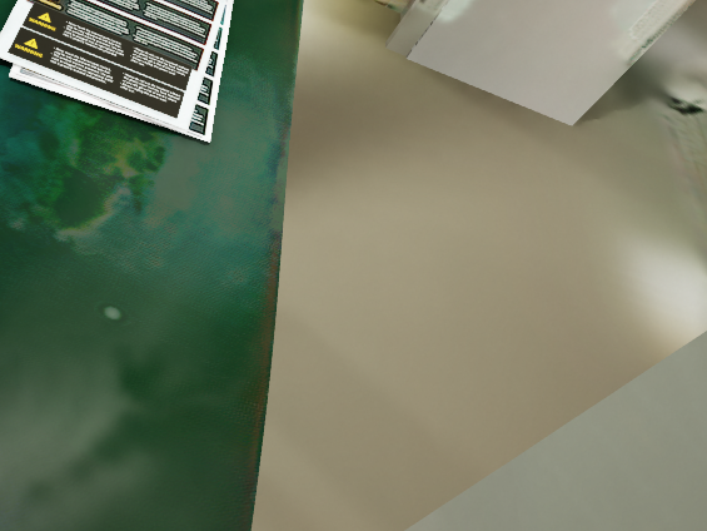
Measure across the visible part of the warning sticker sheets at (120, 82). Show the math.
True size: about 11.0 cm
Edges: (14, 39), (180, 106)
Size in the image = sqrt((180 - 14)^2 + (106 - 39)^2) = 179 px
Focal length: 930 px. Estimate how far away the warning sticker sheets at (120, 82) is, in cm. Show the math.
Distance from the camera = focal length * true size / size in the image = 930 * 11.0 / 179 = 57.2 cm
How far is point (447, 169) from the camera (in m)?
1.944
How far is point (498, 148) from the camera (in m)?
2.072
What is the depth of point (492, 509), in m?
0.240
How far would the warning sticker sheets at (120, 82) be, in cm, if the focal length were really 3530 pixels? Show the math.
Distance from the camera = focal length * true size / size in the image = 3530 * 11.0 / 179 = 216.9 cm
